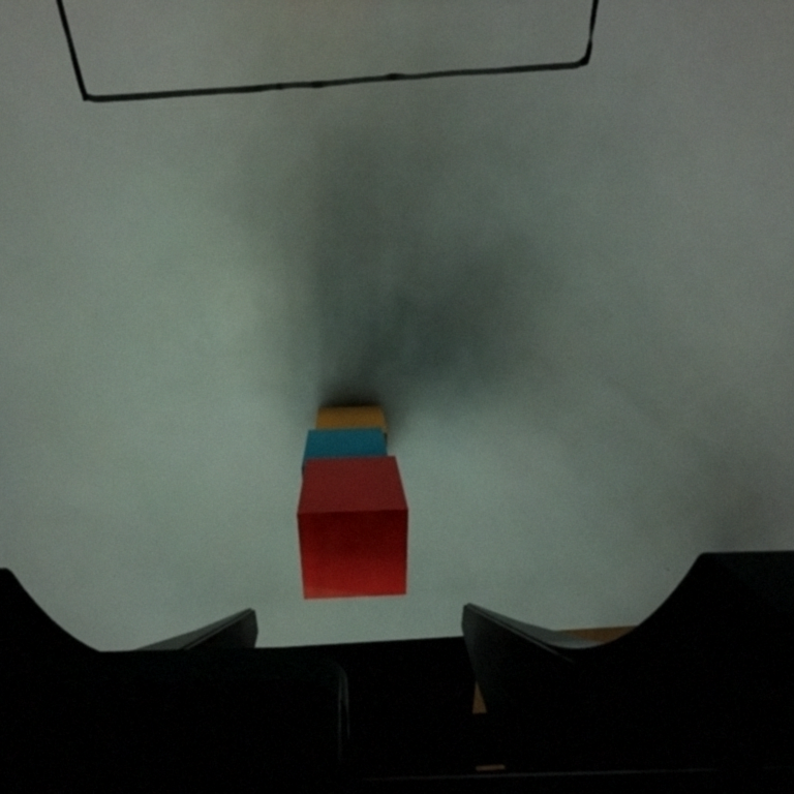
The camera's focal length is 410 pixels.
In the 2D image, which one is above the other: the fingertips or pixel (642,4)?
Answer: pixel (642,4)
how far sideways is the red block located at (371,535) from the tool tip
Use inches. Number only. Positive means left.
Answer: -0.2
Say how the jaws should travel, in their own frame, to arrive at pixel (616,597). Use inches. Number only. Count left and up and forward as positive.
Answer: [-8.1, -5.7, 5.1]
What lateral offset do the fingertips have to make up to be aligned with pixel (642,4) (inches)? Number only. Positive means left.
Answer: -5.4
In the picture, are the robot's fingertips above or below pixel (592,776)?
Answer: above
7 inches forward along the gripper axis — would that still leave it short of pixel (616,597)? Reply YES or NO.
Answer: NO
